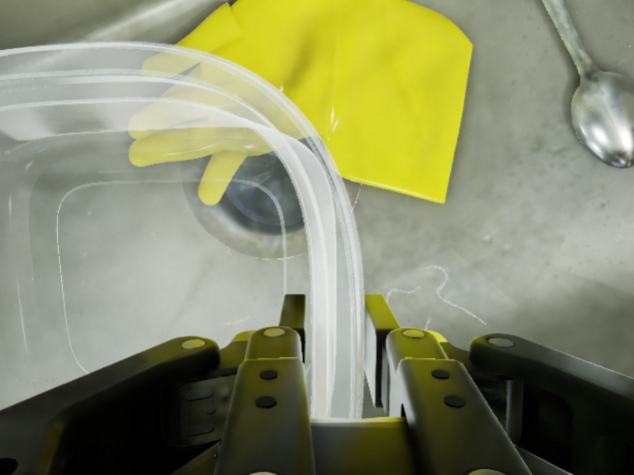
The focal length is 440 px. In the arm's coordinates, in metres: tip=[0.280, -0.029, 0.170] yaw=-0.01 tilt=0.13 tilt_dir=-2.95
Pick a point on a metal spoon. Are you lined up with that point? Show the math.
Metal spoon: pixel (605, 110)
Going straight down, the gripper lands at: (352, 245)
Error right in the image ≈ 0.138 m
Error up in the image ≈ 0.082 m
Image right, in the arm's axes = (cos(yaw), sin(yaw)) = (cos(-0.01), sin(-0.01)) = (1.000, -0.010)
Image up, in the arm's axes = (-sin(yaw), cos(yaw)) = (0.010, 1.000)
Move = error right × image right + error up × image up = 0.138 × (1.000, -0.010) + 0.082 × (0.010, 1.000) = (0.139, 0.081) m
New position = tip + move = (0.280, -0.029) + (0.139, 0.081) = (0.419, 0.052) m
Length of the move = √(0.139² + 0.081²) = 0.161 m
Lined up (within 0.02 m)? 0.161 ≥ 0.02, so no
